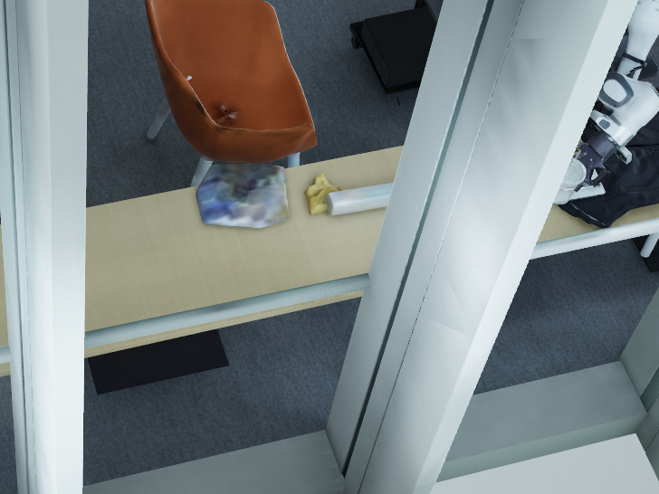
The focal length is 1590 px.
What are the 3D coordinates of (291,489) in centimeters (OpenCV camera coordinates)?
(-11.2, 72.5, 475.5)

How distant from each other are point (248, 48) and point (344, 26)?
0.809 metres

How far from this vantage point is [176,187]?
5356mm

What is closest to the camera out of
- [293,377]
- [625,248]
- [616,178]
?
[616,178]

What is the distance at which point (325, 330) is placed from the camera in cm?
510.7

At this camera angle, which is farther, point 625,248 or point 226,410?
point 625,248

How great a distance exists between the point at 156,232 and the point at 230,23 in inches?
39.65

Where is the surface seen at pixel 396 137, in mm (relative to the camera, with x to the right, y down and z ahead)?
(234, -387, 5610)

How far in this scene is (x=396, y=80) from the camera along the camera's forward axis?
5.575m

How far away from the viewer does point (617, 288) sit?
17.583ft

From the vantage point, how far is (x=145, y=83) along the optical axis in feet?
18.371

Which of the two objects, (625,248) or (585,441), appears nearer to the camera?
(585,441)

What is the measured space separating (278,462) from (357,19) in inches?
74.10

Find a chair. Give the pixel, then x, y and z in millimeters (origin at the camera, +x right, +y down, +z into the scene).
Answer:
(243,96), at (-277, -489, 5157)

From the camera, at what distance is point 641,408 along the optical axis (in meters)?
5.084

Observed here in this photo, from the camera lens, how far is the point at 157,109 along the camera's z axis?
18.172 feet

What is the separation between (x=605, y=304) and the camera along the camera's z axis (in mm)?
5314

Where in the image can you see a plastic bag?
(235, 196)

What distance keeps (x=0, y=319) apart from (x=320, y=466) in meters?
1.162
